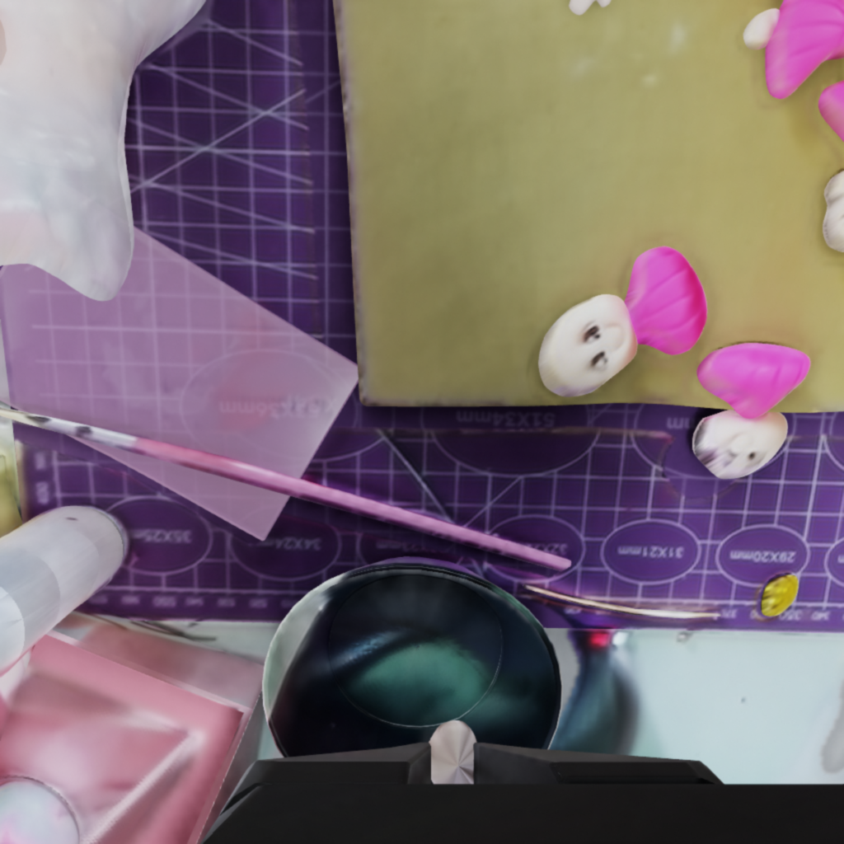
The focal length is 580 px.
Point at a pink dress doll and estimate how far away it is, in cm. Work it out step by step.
Location: (572, 368)
Endpoints: (549, 390), (698, 277)
Size in pixels = sqrt((698 - 549)^2 + (390 - 277)^2) = 187 px
Physical size ≈ 4.8 cm
Distance from the camera = focal length * physical size / size in pixels = 580 * 4.8 / 187 = 14.9 cm
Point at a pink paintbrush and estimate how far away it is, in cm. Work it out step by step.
Location: (209, 466)
Endpoints: (17, 410), (571, 563)
Size in pixels = sqrt((571 - 17)^2 + (563 - 410)^2) = 575 px
Physical size ≈ 17.1 cm
Distance from the camera = focal length * physical size / size in pixels = 580 * 17.1 / 575 = 17.2 cm
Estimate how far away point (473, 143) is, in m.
0.15
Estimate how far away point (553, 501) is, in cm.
18.1
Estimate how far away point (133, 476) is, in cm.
17.9
